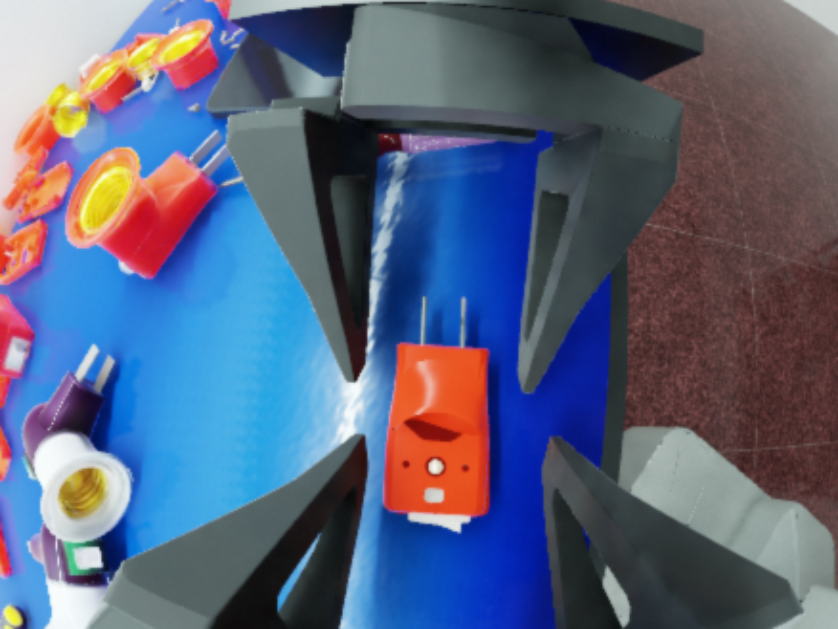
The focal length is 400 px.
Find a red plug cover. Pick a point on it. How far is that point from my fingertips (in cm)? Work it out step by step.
Where the fingertips would meet: at (456, 453), depth ≈ 10.7 cm
Red plug cover: at (442, 404), depth ≈ 10.8 cm
Forward = object depth − fingertip depth = 10.8 − 10.7 = 0.1 cm
Right of the fingertips ≈ -0.4 cm
Down from the fingertips ≈ -1.4 cm
Straight-line distance = √(forward² + right² + down²) = √(0.1² + (-0.4)² + (-1.4)²) = 1.5 cm
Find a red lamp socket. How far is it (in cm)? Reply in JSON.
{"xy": [190, 41], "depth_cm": 16.2}
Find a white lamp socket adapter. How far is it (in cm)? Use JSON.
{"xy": [62, 429], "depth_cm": 9.3}
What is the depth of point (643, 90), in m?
0.07
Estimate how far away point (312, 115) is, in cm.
6.8
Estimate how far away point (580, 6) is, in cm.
6.0
